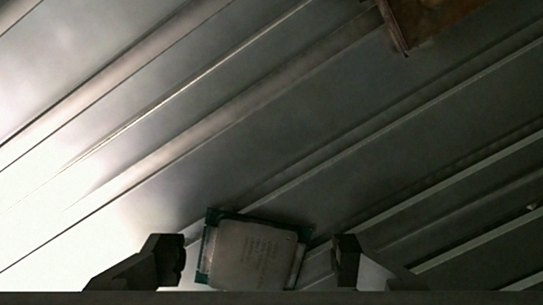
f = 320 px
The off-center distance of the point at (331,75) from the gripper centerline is 3.1 cm to the right.
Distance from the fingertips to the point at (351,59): 9.3 cm.
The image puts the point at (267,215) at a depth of 15.4 cm.
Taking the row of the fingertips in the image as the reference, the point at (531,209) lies above it.
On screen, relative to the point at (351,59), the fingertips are lower.
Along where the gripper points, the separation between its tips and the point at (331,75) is 0.7 cm.
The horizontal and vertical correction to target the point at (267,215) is 0.4 cm to the right and 1.1 cm up.
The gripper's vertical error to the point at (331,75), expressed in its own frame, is 7.7 cm up.
